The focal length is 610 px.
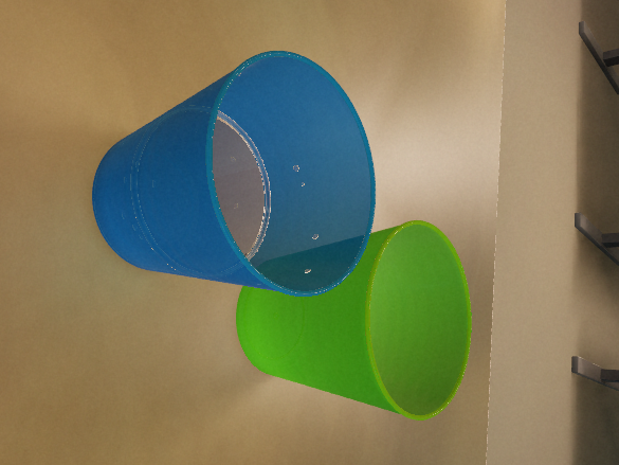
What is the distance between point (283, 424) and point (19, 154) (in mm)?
164

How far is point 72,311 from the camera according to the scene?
0.214 m

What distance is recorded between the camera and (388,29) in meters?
0.382

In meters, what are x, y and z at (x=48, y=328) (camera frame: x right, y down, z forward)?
(-0.088, 0.032, 0.207)

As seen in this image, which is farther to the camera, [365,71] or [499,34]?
[499,34]

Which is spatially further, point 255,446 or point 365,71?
point 365,71

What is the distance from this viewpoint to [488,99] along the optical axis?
1.588 feet

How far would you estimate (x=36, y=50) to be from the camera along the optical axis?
0.211 meters

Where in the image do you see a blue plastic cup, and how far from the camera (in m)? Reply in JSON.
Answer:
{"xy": [247, 186], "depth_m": 0.232}

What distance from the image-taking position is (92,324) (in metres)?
0.219

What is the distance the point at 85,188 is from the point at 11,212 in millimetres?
28

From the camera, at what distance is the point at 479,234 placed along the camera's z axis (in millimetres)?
453

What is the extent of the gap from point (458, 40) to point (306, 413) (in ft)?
0.986

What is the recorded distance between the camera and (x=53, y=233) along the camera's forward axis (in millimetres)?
211

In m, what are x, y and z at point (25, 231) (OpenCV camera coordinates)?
(-0.094, 0.000, 0.204)

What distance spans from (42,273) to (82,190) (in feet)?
0.108

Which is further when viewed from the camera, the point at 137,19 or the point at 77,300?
the point at 137,19

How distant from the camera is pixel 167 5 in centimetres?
25.4
